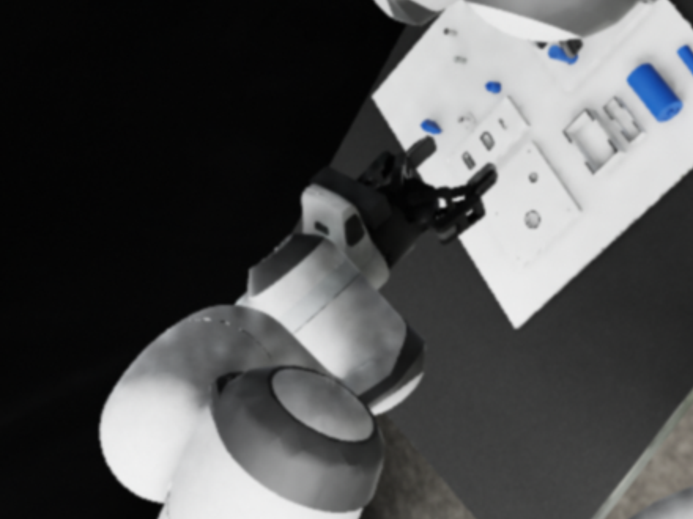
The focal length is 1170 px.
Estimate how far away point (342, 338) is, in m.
1.05
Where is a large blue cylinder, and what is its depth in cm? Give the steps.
Pixel: (660, 93)
Edge pixels: (636, 69), (673, 116)
Size in the image = sqrt((673 - 636)^2 + (116 - 69)^2) = 60 px
Real size: about 6.5 cm
Depth = focal length * real size / size in the image = 1170 * 6.5 / 60 = 126.8 cm
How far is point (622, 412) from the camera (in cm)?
128.4
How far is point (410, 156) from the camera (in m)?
1.29
